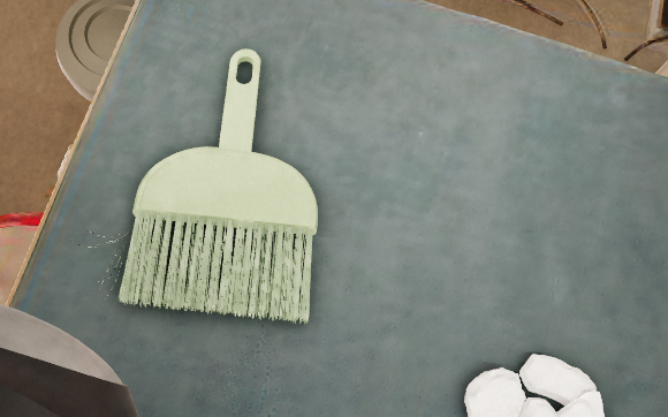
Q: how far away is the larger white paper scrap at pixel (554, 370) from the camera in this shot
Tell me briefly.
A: Depth: 590 millimeters.
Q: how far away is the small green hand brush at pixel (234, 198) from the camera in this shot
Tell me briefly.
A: Depth: 604 millimeters.
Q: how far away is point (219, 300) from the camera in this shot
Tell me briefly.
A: Depth: 581 millimeters.
